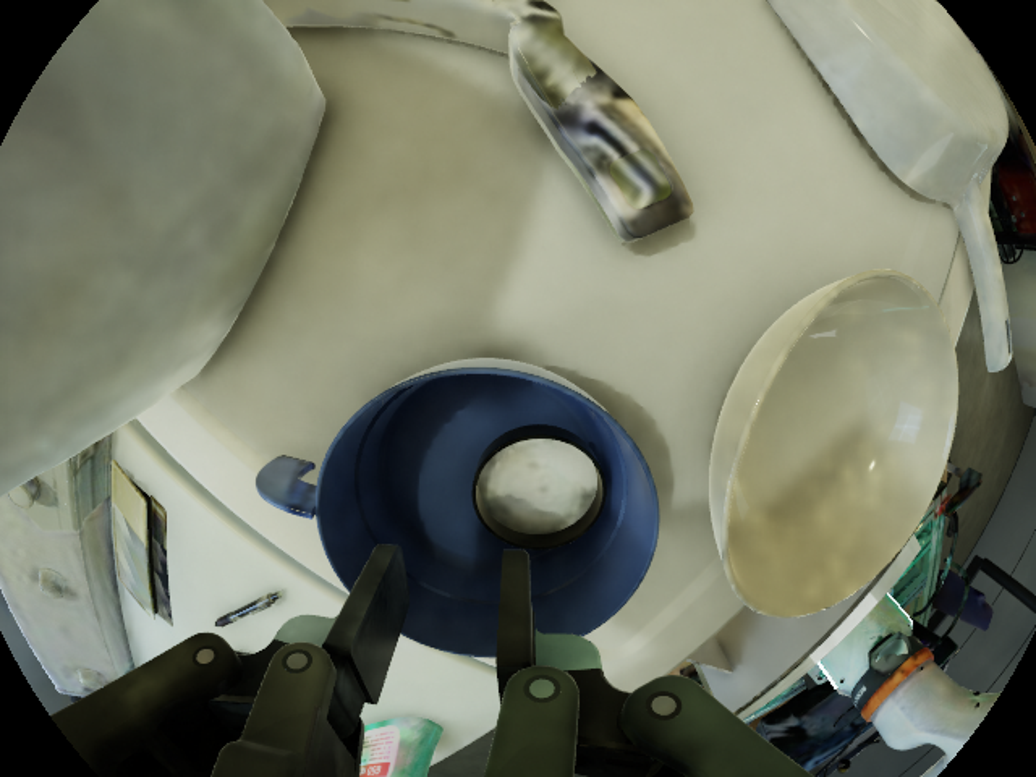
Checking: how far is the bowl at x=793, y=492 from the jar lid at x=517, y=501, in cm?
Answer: around 13.7 cm
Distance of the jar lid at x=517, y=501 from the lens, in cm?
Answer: around 15.5 cm
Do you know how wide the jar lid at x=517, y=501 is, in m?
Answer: around 0.051 m
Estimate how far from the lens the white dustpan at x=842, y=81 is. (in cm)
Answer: around 10.4 cm
